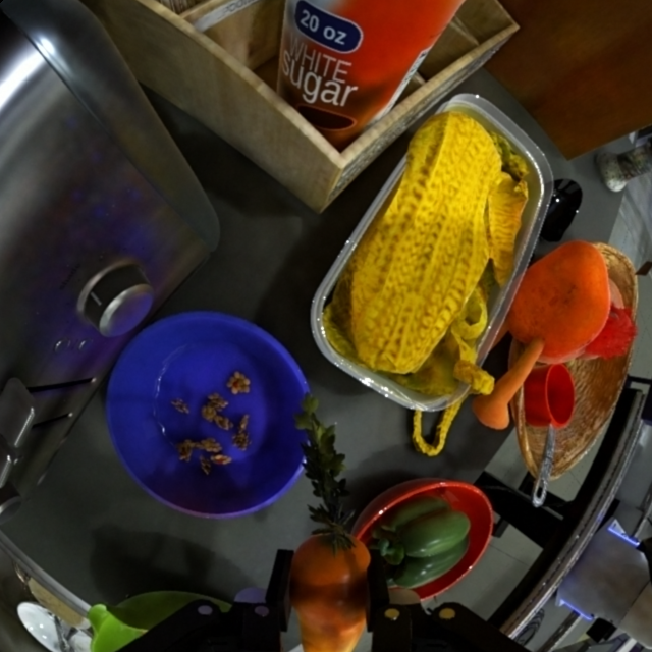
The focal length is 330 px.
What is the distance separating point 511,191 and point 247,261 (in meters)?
0.213

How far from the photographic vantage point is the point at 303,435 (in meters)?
0.213

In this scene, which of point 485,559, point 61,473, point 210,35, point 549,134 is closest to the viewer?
point 210,35

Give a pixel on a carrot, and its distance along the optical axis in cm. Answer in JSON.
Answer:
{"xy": [319, 567], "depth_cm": 10.1}

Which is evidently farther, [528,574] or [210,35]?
[528,574]

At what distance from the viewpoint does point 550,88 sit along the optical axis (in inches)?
9.14

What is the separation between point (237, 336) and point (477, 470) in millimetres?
256

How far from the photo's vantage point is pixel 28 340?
9.2 cm

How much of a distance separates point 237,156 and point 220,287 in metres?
0.109

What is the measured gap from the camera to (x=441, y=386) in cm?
20.4

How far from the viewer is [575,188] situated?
0.252 meters

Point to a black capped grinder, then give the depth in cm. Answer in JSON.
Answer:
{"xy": [640, 162], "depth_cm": 24.0}

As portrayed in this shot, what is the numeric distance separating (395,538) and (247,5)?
0.400 m

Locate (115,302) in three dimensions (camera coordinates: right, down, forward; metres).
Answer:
(-0.086, -0.010, 0.113)

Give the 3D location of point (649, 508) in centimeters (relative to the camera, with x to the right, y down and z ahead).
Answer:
(66.2, 37.0, 34.7)

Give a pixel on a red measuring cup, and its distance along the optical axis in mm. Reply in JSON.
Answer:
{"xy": [554, 405], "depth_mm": 260}

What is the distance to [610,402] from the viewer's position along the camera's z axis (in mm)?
238

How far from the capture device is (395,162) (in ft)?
0.838

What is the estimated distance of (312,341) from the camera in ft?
0.807

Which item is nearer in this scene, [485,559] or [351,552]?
[351,552]
